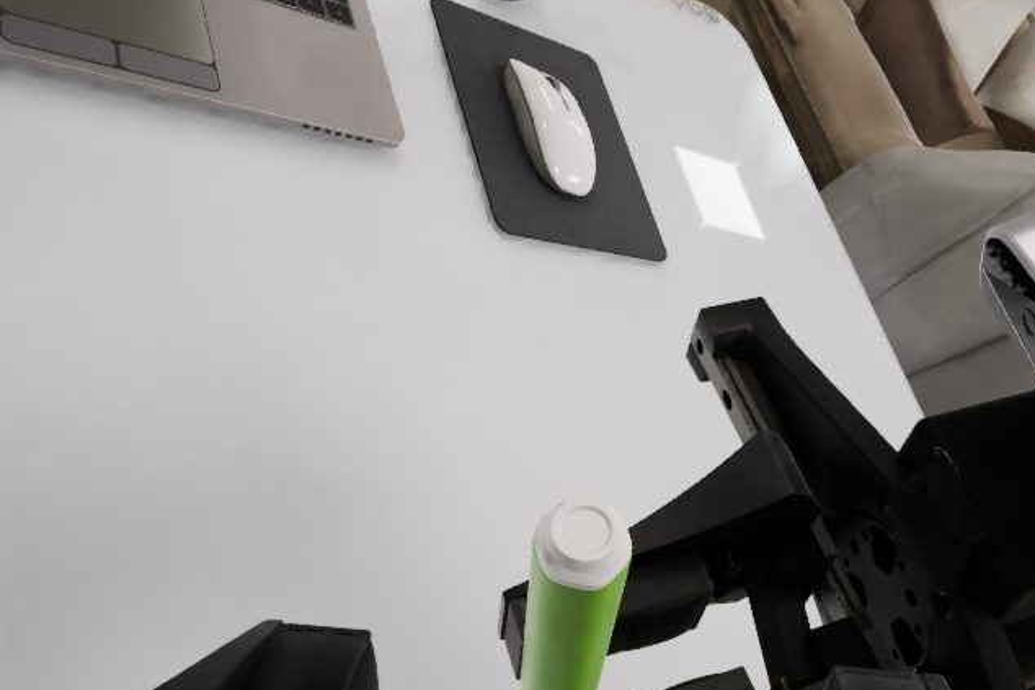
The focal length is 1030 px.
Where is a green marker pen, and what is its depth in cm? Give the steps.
Pixel: (567, 676)
Edges: (525, 628), (612, 636)
Size in the image = sqrt((612 - 525)^2 + (636 - 628)^2) = 87 px
Actual size: about 1.4 cm
Depth = focal length * actual size / size in the image = 1030 * 1.4 / 87 = 16.6 cm
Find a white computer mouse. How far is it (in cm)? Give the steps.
Pixel: (560, 129)
Edges: (528, 65), (580, 195)
Size in the image = sqrt((580 - 528)^2 + (195 - 65)^2) = 140 px
Actual size: about 10.0 cm
Depth = focal length * actual size / size in the image = 1030 * 10.0 / 140 = 73.6 cm
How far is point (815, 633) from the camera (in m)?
0.209
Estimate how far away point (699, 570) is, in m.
0.215
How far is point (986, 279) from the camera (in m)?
0.199
